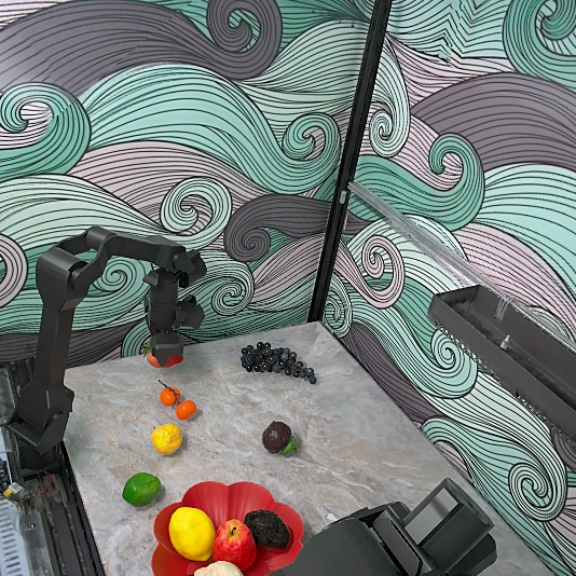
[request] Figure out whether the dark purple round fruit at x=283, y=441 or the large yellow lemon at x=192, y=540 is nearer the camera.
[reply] the large yellow lemon
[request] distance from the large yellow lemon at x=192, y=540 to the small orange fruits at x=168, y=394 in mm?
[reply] 372 mm
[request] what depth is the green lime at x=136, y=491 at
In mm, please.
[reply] 1018 mm
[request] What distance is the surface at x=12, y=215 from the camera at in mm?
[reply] 1151 mm
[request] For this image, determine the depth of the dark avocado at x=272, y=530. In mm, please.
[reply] 974 mm
